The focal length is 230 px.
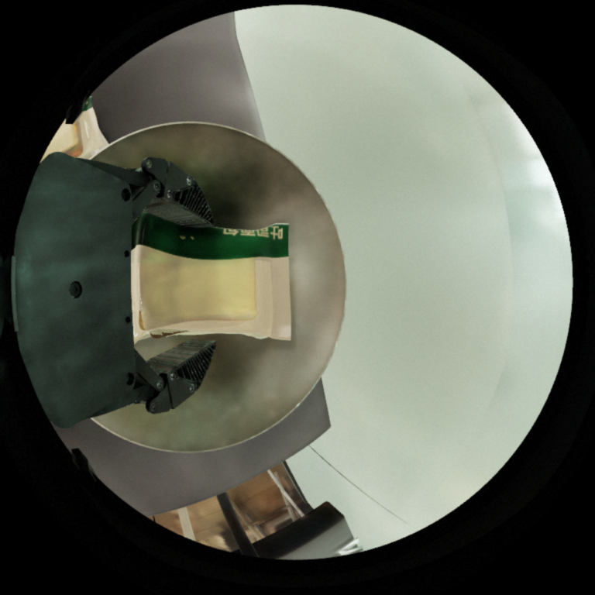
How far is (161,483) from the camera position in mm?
240

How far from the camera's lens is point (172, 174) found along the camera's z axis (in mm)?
105

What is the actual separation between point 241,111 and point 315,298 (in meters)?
0.330

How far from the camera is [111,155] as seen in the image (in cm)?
11.2

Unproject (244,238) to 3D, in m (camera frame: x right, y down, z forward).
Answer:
(-0.046, -0.051, 0.188)

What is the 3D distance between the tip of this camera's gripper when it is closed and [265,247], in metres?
0.061

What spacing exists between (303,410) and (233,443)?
9.00 inches

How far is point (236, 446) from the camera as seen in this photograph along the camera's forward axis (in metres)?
0.313

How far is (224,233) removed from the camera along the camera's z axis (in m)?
0.182

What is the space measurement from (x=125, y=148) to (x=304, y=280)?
229 mm

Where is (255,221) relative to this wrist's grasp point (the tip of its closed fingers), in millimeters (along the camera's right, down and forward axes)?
(30, -76, 62)

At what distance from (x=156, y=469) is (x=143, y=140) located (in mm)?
436

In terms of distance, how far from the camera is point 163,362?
4.82 inches

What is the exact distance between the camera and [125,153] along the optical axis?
122 millimetres

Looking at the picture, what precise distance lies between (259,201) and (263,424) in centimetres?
23.4

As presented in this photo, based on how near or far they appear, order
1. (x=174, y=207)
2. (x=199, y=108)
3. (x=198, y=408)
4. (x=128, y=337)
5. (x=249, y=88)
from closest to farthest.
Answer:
1. (x=128, y=337)
2. (x=174, y=207)
3. (x=198, y=408)
4. (x=199, y=108)
5. (x=249, y=88)

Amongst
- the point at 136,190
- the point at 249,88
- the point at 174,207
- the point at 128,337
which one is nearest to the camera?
the point at 128,337

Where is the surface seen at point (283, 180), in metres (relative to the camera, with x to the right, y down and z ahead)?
(-0.014, -0.117, 0.205)

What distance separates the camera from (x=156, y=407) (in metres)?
0.095

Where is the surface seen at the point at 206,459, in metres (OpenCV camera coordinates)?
(-0.150, 0.266, 0.285)

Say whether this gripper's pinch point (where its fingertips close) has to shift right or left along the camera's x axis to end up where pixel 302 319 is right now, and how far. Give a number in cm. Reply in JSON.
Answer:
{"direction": "right", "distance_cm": 8.5}

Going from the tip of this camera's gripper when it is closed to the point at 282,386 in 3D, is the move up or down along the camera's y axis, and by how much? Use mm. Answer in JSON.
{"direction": "down", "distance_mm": 108}

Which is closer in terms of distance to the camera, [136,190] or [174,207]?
[136,190]

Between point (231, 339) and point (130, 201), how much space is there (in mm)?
225

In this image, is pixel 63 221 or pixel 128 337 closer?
pixel 63 221

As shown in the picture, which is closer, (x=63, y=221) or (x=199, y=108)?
(x=63, y=221)

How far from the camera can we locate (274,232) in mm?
212
